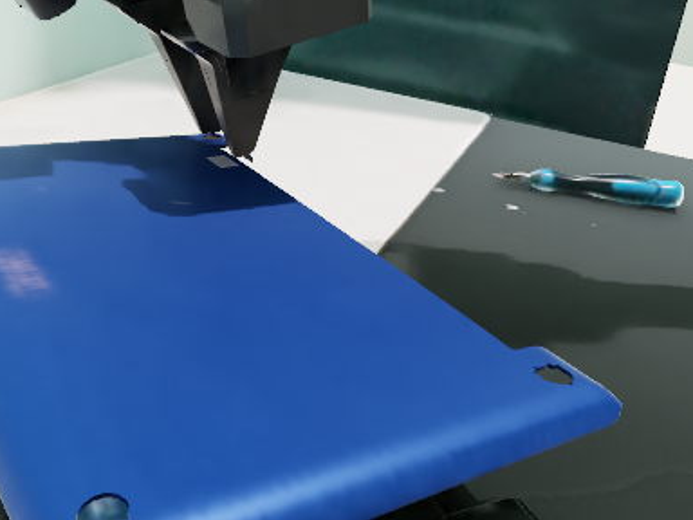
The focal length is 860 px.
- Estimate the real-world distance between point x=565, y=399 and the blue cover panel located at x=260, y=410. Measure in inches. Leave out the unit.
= 3.4
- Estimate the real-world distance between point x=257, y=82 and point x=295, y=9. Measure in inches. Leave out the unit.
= 3.3
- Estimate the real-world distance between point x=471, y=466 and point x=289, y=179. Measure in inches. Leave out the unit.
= 12.9
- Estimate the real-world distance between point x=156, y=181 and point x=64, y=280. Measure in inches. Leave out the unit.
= 3.8
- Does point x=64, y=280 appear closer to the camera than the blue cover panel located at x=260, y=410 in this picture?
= No
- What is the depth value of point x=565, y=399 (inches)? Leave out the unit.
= 9.3
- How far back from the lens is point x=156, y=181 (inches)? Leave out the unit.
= 13.7
